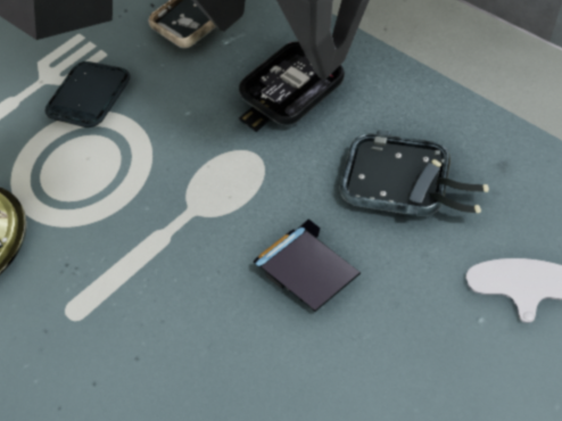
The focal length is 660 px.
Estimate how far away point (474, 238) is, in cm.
26.8
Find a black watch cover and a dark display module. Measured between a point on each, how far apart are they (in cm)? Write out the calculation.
Black watch cover: pixel (79, 88), depth: about 33.7 cm
Dark display module: pixel (304, 269), depth: about 26.4 cm
Gap across the image: about 14.4 cm
Depth gap = 33.7 - 26.4 = 7.3 cm
Total distance = sqrt(gap across the image^2 + depth gap^2) = sqrt(14.4^2 + 7.3^2) = 16.1 cm
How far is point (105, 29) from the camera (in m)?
0.362
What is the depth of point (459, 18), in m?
0.334
